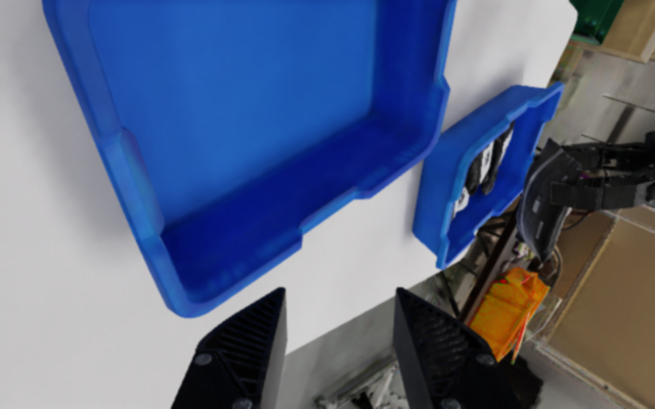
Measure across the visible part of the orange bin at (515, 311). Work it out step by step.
True size ≈ 18.0 cm
Edges: (481, 299), (527, 322)
Size in the image = √((527 − 481)² + (322 − 299)²) = 51 px
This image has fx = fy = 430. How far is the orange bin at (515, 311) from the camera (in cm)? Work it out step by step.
Depth = focal length × true size ÷ size in the image = 430 × 18.0 ÷ 51 = 151.8 cm
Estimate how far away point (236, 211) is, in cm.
37.2
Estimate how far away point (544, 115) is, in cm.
77.0
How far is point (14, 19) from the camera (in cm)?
22.2
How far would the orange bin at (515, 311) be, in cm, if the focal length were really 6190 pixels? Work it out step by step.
Depth = focal length × true size ÷ size in the image = 6190 × 18.0 ÷ 51 = 2184.7 cm
